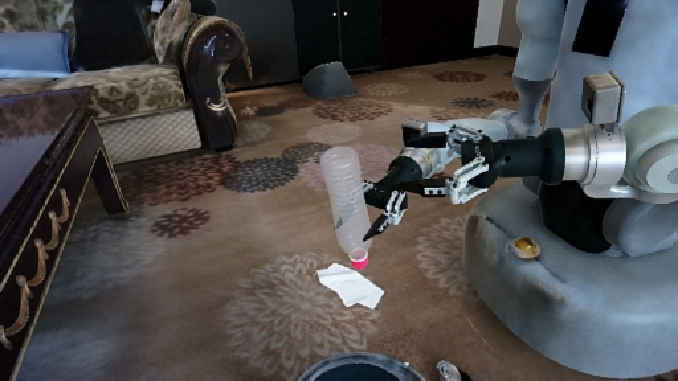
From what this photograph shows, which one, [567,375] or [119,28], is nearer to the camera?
[567,375]

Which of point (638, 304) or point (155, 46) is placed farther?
point (155, 46)

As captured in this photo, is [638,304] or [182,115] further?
[182,115]

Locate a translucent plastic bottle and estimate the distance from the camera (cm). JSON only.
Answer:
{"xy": [351, 237], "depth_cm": 56.8}

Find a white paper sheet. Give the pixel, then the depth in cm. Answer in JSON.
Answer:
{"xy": [338, 278], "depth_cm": 109.2}

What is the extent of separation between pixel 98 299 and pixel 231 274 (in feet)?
1.273

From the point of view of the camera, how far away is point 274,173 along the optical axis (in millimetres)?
1751

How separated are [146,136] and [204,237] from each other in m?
0.820

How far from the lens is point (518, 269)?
764 mm

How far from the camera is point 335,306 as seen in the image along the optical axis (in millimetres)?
1006

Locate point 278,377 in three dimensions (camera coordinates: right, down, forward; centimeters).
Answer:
(-14.0, 43.4, 82.9)

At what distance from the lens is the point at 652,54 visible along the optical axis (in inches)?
20.36

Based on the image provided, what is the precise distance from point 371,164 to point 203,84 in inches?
37.10

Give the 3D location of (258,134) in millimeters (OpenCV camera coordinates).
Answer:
(-504, -354, 2249)

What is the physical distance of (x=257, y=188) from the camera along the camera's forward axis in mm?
1630

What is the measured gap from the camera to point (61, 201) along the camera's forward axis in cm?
84.8

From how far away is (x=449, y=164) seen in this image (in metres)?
1.741

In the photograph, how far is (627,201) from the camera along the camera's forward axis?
0.628 metres

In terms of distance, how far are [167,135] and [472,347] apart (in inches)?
66.77
